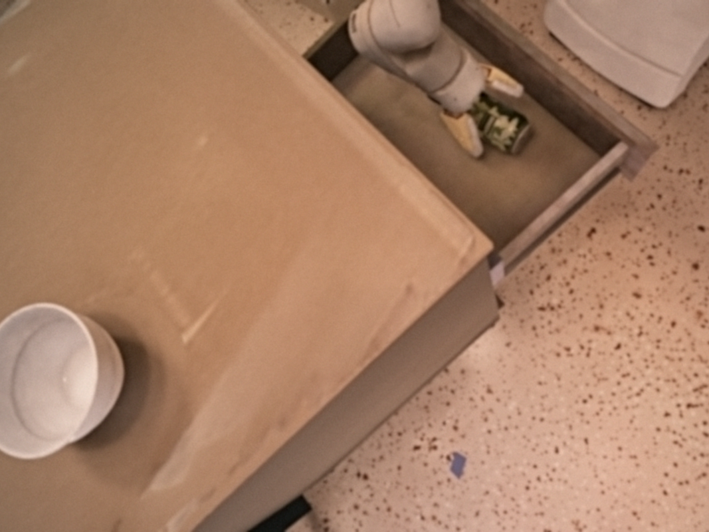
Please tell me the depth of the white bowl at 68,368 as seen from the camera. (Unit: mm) 494 mm
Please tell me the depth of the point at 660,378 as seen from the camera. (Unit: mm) 1089 mm
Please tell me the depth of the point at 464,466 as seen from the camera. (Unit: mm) 1180 mm
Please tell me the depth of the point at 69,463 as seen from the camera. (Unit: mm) 482 mm
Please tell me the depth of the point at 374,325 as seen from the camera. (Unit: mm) 419 mm
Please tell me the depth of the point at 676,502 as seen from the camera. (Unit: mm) 1043 mm
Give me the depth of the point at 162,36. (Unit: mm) 536 mm
